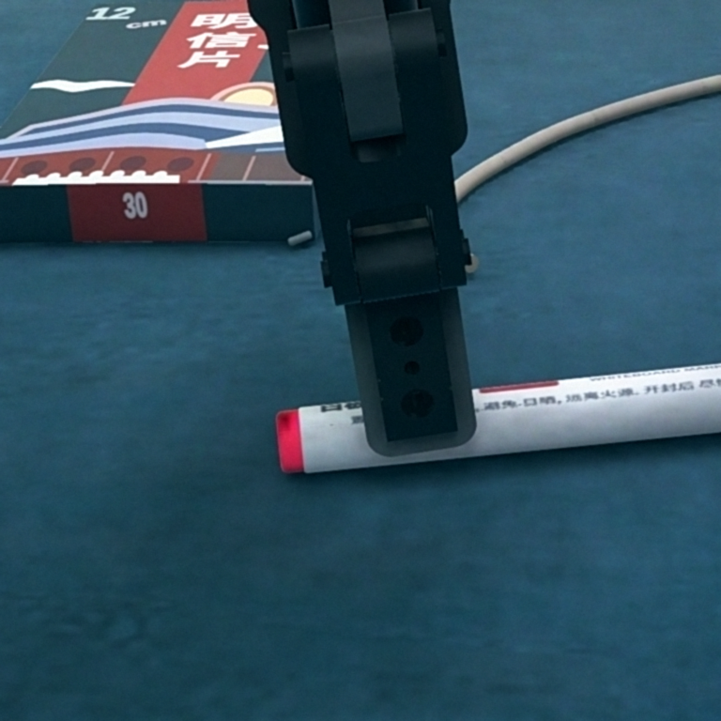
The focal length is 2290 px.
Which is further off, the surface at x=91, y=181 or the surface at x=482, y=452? The surface at x=91, y=181, by depth.
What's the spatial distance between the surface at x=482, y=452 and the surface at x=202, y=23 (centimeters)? My estimate is 26.2 centimetres.
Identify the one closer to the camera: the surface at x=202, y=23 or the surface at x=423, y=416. Looks like the surface at x=423, y=416.
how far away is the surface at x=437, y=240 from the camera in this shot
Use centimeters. 40.4 centimetres.
